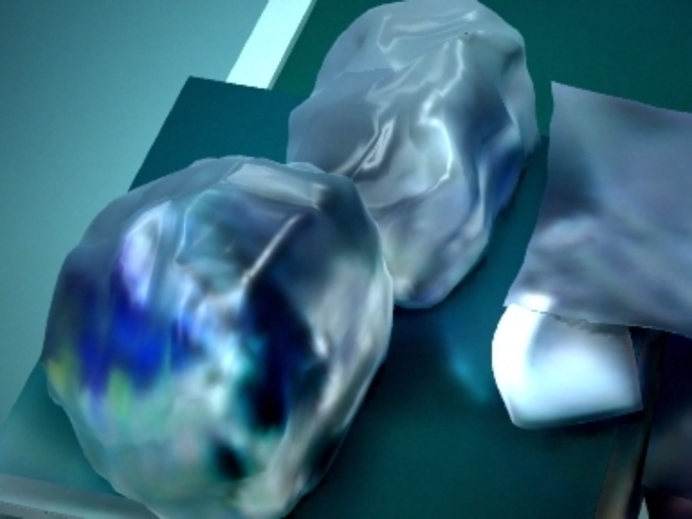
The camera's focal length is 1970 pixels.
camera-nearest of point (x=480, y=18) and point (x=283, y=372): point (x=283, y=372)
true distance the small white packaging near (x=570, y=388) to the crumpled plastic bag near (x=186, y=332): 0.225 meters
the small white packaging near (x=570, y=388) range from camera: 1.143 meters
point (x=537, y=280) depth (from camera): 1.186 meters
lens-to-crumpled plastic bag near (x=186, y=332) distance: 1.105 meters
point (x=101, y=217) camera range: 1.212 meters
